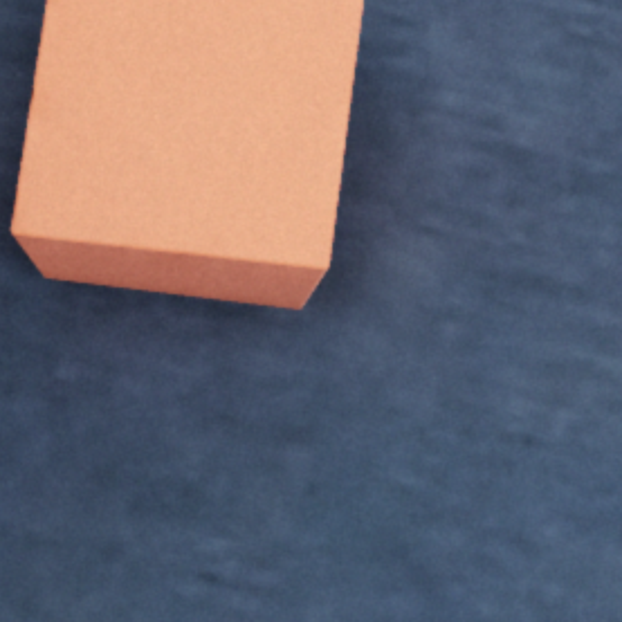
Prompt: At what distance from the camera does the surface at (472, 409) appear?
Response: 178 mm.

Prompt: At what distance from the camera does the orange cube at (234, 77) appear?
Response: 145 mm.

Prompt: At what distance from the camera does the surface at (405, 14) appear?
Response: 184 mm.

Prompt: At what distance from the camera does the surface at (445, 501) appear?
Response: 176 mm.

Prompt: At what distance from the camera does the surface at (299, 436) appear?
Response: 175 mm.

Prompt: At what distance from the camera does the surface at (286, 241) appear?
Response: 143 mm.

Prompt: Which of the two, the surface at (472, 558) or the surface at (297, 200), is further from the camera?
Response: The surface at (472, 558).

